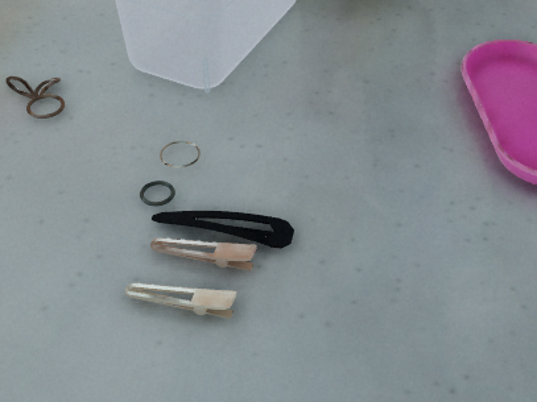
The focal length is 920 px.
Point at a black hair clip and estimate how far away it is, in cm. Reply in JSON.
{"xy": [279, 233], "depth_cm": 43.1}
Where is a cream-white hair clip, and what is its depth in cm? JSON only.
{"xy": [215, 298], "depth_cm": 39.1}
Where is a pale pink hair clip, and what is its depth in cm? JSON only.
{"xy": [223, 253], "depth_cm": 41.2}
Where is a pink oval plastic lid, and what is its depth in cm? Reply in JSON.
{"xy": [535, 81], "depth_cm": 53.4}
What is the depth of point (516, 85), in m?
0.530
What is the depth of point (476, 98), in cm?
50.3
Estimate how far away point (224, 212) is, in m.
0.436
